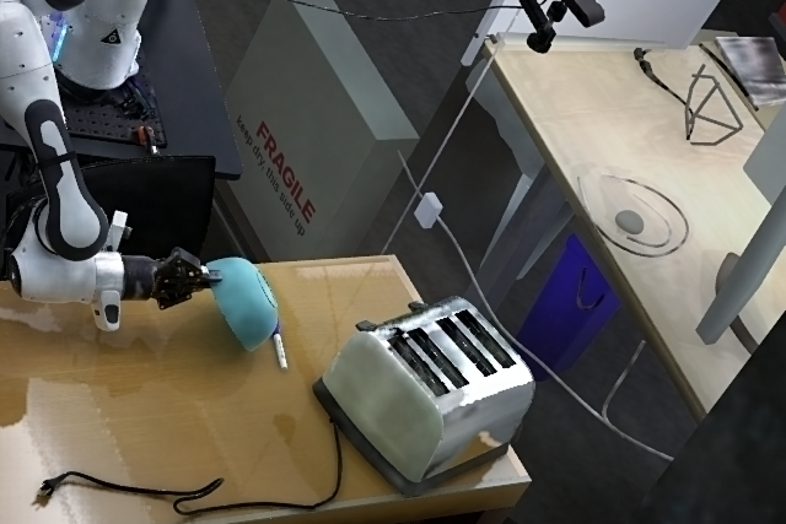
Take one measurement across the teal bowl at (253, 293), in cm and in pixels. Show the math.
True span ≈ 15.6 cm
Edge pixels: (225, 257), (266, 339)
Apparent span = sqrt((266 - 225)^2 + (339 - 257)^2) = 92 px
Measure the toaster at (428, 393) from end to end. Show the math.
True span ≈ 33.7 cm
Edge pixels: (361, 321), (491, 460)
Apparent span = sqrt((491 - 361)^2 + (460 - 321)^2) = 190 px
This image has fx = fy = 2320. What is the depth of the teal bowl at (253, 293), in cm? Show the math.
Distance = focal length * true span / apparent span = 2320 * 15.6 / 92 = 393.4 cm
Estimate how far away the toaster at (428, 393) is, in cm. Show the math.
Distance = focal length * true span / apparent span = 2320 * 33.7 / 190 = 411.5 cm
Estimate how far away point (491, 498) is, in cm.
404.2
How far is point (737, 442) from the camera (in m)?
4.028
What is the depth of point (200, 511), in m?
3.693
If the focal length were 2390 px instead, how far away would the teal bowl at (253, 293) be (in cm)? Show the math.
Distance = focal length * true span / apparent span = 2390 * 15.6 / 92 = 405.3 cm
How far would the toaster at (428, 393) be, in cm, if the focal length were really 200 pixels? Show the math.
Distance = focal length * true span / apparent span = 200 * 33.7 / 190 = 35.5 cm
